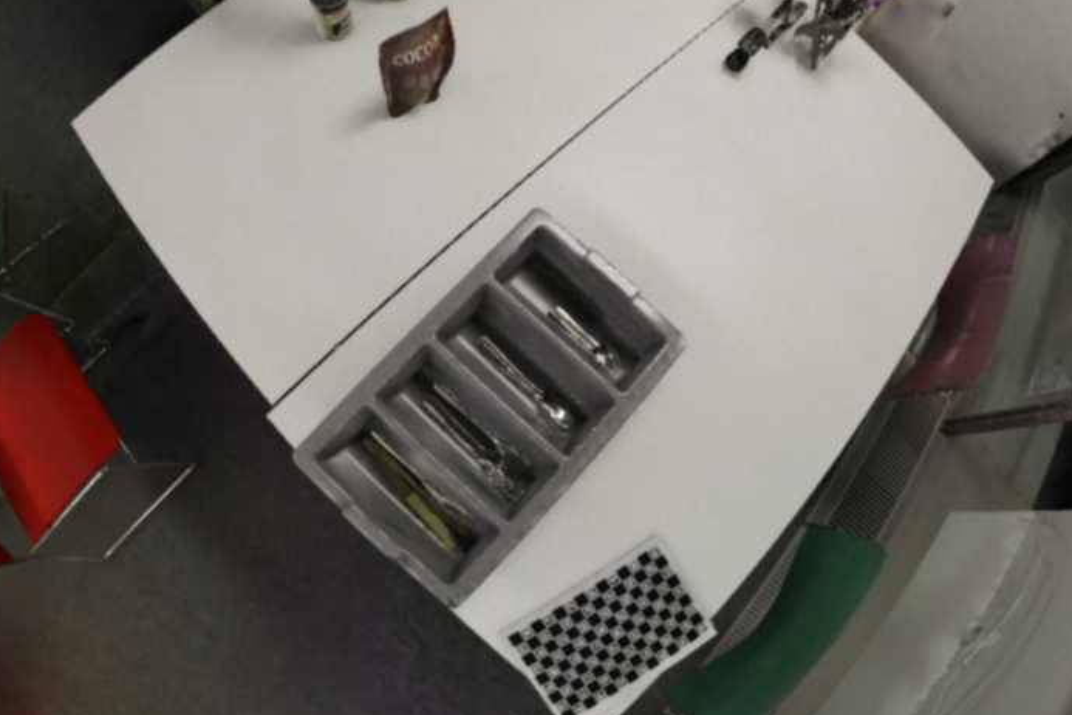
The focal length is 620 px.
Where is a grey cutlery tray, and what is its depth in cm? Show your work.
Location: (515, 263)
Opposite edges: (367, 538), (618, 272)
Size in pixels = √((618 - 367)² + (538 - 272)²) = 366 px
True size ≈ 52.7 cm
Distance from the camera = focal length · true size / size in pixels = 620 · 52.7 / 366 = 89.3 cm
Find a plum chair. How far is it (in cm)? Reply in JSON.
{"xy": [966, 344], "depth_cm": 114.7}
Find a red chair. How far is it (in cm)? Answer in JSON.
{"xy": [59, 449], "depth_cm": 107.5}
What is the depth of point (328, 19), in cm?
104.2
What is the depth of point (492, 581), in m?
0.884
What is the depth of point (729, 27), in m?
1.241
